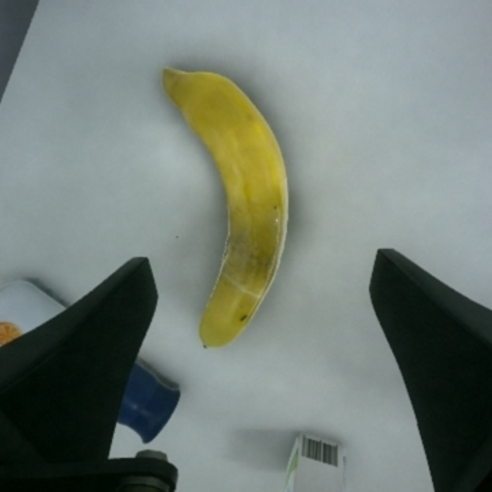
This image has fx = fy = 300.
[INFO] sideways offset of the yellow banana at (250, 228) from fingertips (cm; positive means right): -0.6
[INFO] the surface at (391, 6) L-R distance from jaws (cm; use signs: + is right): 5.5
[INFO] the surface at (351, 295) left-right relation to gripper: right
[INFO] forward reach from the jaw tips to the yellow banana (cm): 4.2
